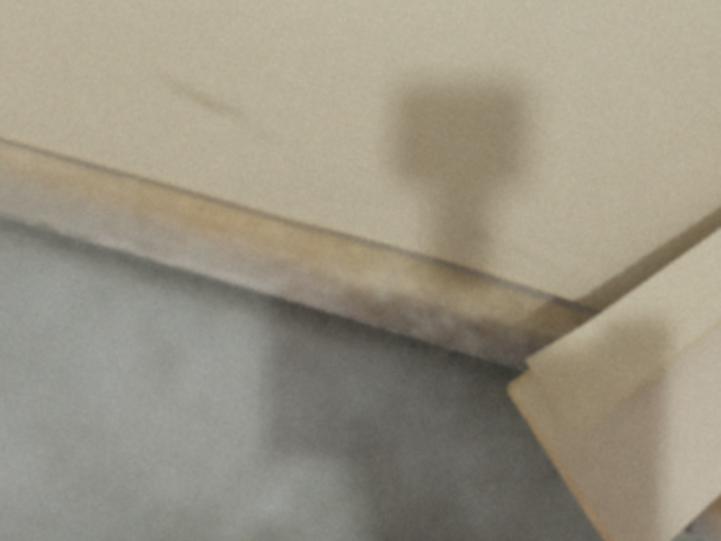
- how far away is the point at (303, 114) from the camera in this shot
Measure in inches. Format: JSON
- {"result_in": 8.0}
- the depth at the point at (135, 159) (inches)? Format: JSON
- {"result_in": 8.0}
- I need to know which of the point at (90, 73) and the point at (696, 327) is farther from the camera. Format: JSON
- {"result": "point at (90, 73)"}
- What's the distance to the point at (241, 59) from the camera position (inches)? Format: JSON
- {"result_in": 8.2}
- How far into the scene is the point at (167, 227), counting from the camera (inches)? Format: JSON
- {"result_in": 8.4}
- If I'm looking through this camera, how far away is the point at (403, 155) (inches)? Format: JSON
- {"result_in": 7.9}
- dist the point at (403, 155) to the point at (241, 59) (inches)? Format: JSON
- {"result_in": 2.6}
